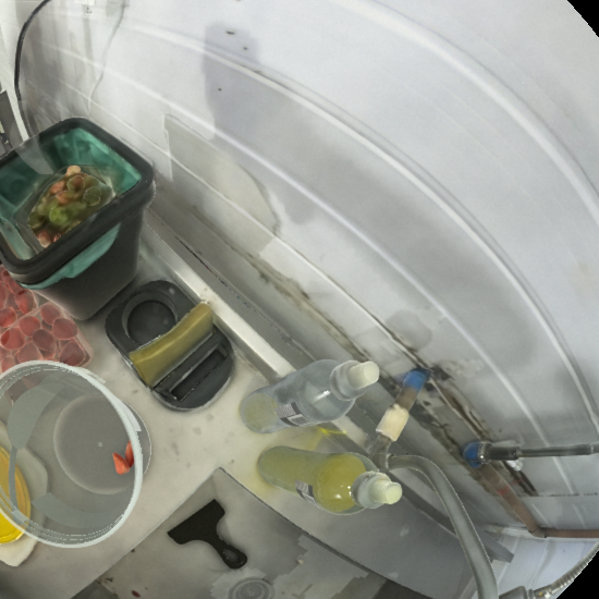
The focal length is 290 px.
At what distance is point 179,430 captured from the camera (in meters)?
0.340

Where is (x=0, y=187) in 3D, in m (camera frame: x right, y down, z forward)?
(-0.337, -0.130, 0.191)

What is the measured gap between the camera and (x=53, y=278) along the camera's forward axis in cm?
19.5

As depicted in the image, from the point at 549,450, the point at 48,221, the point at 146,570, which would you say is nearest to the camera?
the point at 48,221

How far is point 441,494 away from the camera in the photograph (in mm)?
208

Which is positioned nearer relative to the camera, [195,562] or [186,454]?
[186,454]

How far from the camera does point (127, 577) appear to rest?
32.3cm

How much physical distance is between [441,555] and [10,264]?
2.616ft

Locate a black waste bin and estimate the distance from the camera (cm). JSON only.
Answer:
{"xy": [81, 251], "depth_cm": 21.0}

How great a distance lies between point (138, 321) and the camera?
1.222 feet

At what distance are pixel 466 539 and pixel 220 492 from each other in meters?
0.477

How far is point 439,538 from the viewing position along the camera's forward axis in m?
0.398

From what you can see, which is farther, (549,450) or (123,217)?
(549,450)

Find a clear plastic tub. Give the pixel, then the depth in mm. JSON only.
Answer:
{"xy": [38, 487], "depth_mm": 173}

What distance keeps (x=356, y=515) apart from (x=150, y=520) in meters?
0.305

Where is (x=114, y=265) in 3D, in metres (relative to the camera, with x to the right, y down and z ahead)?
(-0.217, -0.041, 0.297)

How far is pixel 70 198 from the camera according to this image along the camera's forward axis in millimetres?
240

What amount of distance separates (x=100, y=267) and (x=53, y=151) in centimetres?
17.3

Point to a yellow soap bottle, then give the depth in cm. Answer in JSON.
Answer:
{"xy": [325, 477], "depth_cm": 20.5}

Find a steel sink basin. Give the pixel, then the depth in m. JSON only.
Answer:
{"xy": [158, 571], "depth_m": 0.357}

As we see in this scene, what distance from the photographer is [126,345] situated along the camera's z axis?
32.6cm
